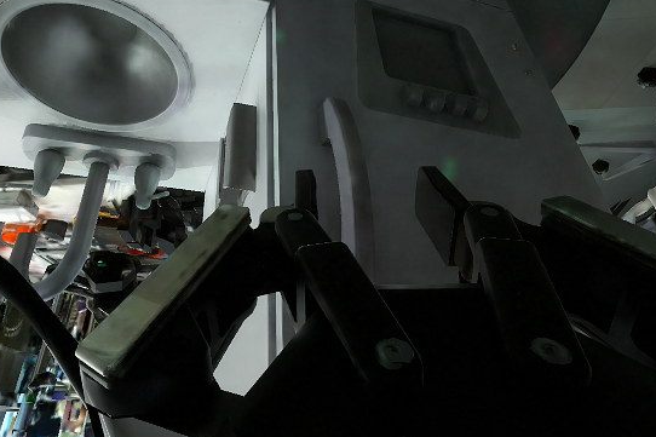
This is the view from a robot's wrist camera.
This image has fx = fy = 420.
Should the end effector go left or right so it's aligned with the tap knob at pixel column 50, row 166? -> Left.
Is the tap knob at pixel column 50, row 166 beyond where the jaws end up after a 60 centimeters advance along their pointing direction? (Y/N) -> N.
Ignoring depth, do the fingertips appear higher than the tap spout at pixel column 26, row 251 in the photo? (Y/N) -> Y.
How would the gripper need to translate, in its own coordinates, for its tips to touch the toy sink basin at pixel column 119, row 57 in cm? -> Left by 20.3 centimeters, up by 1.6 centimeters, forward by 27.7 centimeters.
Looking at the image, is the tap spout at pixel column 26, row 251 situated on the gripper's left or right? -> Left.
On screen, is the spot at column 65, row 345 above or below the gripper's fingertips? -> Below.
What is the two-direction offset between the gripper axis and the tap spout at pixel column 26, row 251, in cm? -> Left by 29.6 centimeters, down by 16.9 centimeters.
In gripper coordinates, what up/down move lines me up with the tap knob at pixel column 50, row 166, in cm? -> Down by 8.6 centimeters.
